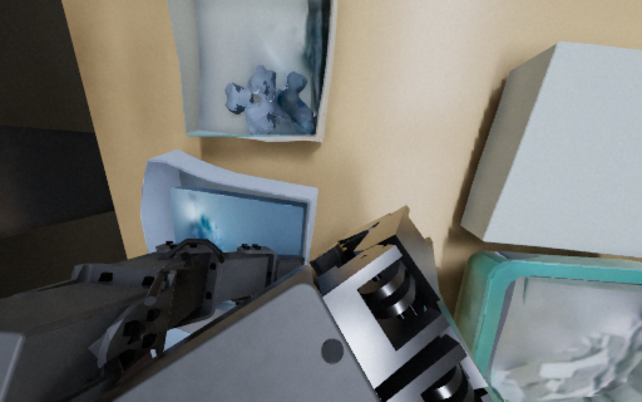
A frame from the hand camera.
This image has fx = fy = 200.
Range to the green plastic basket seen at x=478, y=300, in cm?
18.1 cm
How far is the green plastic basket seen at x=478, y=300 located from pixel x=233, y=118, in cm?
29.2 cm
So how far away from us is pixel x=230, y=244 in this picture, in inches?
6.6 in
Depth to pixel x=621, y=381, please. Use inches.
6.8 in
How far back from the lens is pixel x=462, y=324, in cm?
20.4 cm
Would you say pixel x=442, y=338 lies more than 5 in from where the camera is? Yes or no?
no
